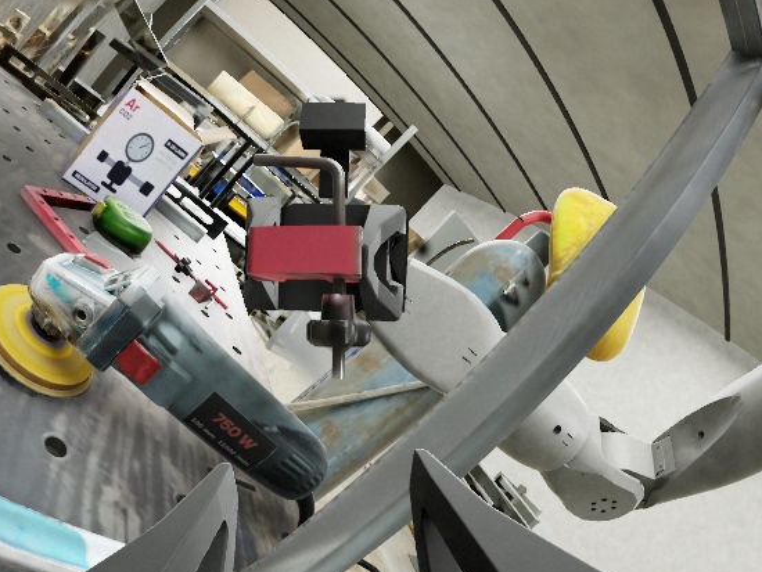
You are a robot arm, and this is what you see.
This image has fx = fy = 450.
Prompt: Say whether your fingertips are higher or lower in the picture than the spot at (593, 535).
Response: higher

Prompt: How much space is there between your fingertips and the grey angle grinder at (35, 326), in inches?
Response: approx 10.1 in

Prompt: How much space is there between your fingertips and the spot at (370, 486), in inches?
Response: approx 4.3 in

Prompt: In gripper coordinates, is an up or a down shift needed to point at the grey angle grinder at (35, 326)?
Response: down

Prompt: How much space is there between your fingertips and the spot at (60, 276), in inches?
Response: approx 8.9 in

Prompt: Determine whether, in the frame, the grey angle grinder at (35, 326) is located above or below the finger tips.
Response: above

